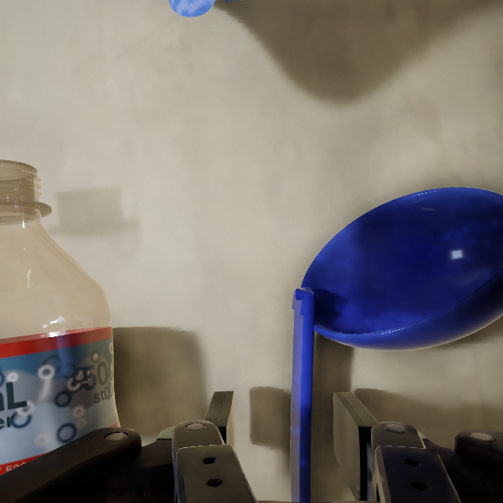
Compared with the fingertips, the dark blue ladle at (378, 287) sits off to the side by 36 mm right.
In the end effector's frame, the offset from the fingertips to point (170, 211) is 43 mm left, 77 mm up and 17 mm forward.
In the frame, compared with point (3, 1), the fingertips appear lower.
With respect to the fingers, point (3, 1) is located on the left.
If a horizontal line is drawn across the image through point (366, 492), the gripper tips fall above it.
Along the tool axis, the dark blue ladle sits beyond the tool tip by 6 mm.
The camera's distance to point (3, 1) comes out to 187 mm.
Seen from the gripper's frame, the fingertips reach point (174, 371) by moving 41 mm left, 14 mm up and 16 mm forward.
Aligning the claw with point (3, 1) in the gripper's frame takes 116 mm left and 167 mm up.
